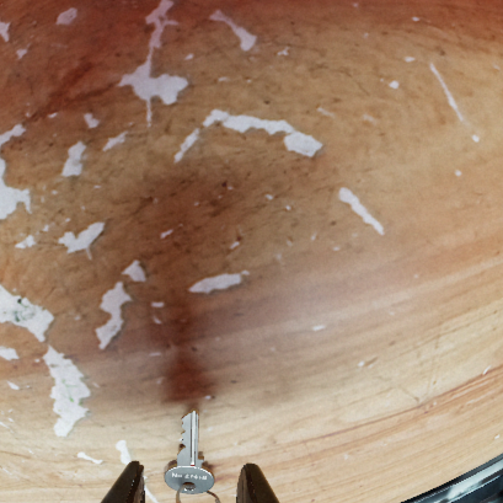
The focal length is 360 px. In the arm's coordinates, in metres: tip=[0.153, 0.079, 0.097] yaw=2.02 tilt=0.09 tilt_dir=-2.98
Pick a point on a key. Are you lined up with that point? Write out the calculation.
Key: pixel (202, 476)
Where the gripper would land: (194, 427)
Error right in the image ≈ 0.004 m
Error up in the image ≈ -0.024 m
Image right, in the arm's axes = (cos(yaw), sin(yaw)) = (cos(2.02), sin(2.02)) = (-0.434, 0.901)
Image up, in the arm's axes = (-sin(yaw), cos(yaw)) = (-0.901, -0.434)
Move = error right · image right + error up · image up = 0.004 · (-0.434, 0.901) + (-0.024) · (-0.901, -0.434) = (0.020, 0.014) m
Goal = tip + move = (0.153, 0.079) + (0.020, 0.014) = (0.173, 0.093) m
Length of the move = √(0.020² + 0.014²) = 0.024 m
Lined up (within 0.02 m)? 0.024 ≥ 0.02, so no
